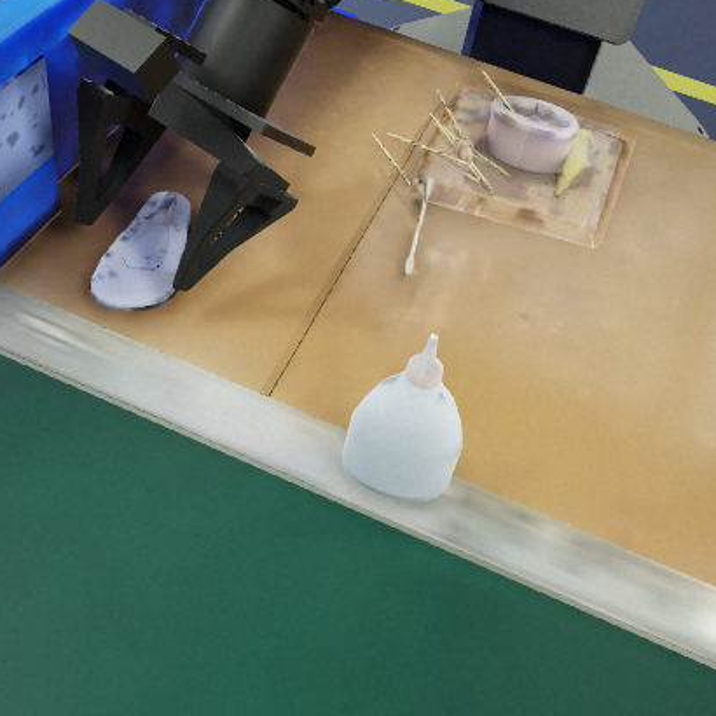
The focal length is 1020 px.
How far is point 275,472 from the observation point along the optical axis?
1.671 feet

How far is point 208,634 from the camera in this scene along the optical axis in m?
0.454

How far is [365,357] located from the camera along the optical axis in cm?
56.2

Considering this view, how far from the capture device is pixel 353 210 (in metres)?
0.635

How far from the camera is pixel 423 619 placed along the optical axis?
47.5cm

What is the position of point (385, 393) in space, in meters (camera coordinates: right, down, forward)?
(0.012, 0.016, 0.459)

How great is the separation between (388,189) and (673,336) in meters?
0.194

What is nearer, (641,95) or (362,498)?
(362,498)

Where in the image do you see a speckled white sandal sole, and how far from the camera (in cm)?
(137, 273), 56.7 cm

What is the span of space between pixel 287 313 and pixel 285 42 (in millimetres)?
148

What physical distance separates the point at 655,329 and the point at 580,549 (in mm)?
164

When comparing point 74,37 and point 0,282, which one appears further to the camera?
point 0,282

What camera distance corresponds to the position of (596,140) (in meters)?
0.702

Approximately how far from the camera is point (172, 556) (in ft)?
1.558

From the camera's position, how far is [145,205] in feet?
1.975

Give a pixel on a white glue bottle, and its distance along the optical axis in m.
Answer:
(414,430), 0.460 m

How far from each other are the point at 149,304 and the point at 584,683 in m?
0.290

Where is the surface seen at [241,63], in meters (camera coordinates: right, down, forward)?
(-0.058, -0.148, 0.508)

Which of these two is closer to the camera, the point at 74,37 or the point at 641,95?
the point at 74,37
